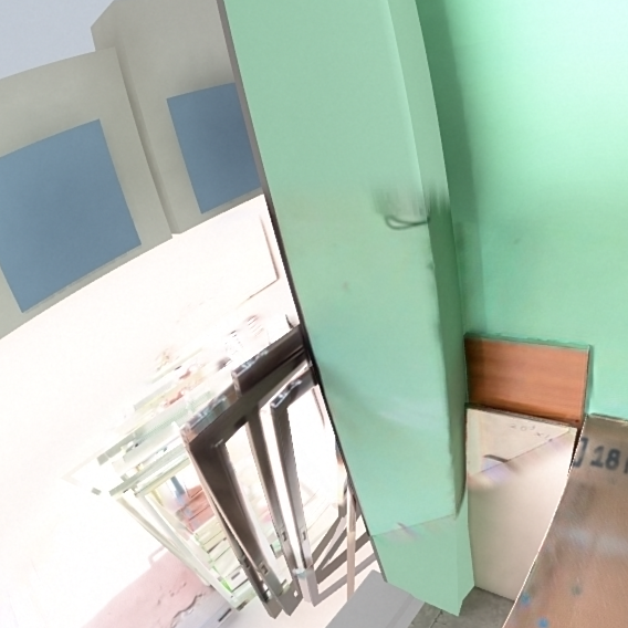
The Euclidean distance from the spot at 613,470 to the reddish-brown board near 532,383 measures 8.1 in.
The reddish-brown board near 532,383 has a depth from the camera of 25.4 in.
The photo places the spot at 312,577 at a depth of 52.6 in.
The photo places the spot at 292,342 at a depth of 32.2 in.
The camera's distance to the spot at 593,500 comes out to 18.5 in.
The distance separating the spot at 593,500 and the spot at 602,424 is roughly 6.0 in.
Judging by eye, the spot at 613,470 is 19.5 in from the camera.
